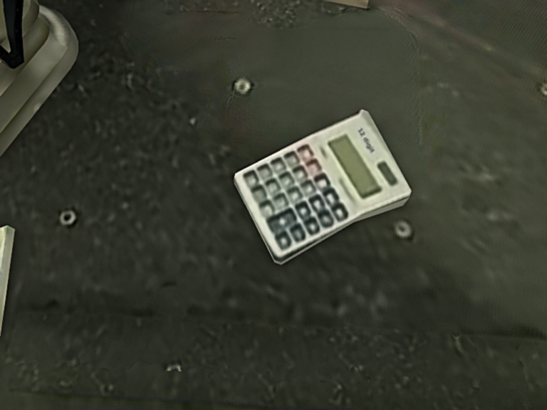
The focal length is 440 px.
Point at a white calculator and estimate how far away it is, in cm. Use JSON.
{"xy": [280, 194], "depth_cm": 38.5}
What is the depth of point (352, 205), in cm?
37.8
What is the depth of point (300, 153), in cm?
39.7
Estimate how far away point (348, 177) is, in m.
0.385
